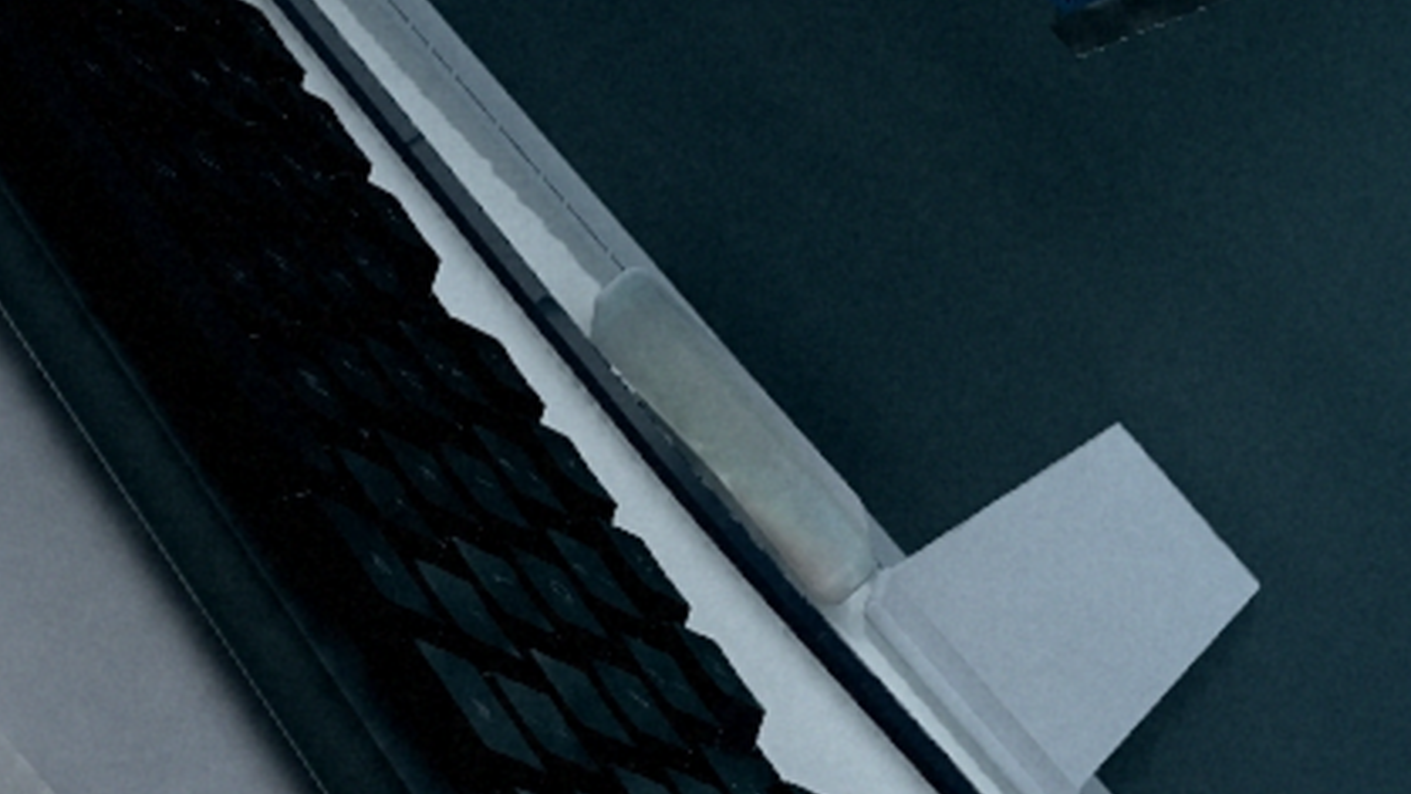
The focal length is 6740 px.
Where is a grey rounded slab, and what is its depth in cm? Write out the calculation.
Location: (673, 346)
Endpoints: (606, 287), (867, 580)
Size in pixels = sqrt((867 - 606)**2 + (580 - 287)**2) = 392 px
Real size ~ 6.8 cm
Distance = focal length * real size / size in pixels = 6740 * 6.8 / 392 = 116.9 cm
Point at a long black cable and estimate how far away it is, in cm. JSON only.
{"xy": [393, 133], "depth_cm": 114.1}
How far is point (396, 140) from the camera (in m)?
1.141
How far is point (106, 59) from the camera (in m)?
0.872
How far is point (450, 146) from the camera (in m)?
1.205
